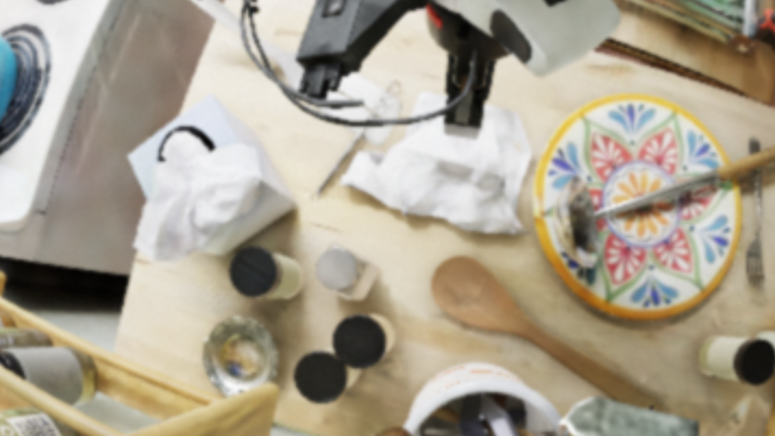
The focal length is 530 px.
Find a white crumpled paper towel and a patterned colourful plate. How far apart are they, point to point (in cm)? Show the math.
White crumpled paper towel: at (429, 182), depth ≈ 57.5 cm
Patterned colourful plate: at (660, 138), depth ≈ 59.1 cm
Gap in the image plane ≈ 28.6 cm
Depth gap = 59.1 - 57.5 = 1.6 cm
Distance = √(gap in the image plane² + depth gap²) = √(28.6² + 1.6²) = 28.6 cm
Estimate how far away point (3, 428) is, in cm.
17.8
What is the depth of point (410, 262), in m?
0.584
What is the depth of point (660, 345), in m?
0.551
